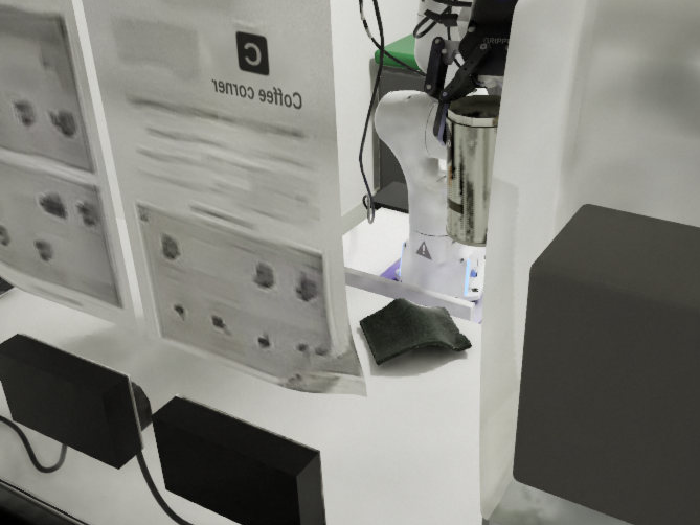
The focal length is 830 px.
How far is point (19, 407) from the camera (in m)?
0.81
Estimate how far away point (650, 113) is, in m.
0.55
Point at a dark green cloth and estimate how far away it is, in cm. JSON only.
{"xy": [416, 323], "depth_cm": 120.1}
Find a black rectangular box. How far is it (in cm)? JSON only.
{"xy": [258, 459], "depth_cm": 65.1}
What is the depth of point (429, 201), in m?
1.51
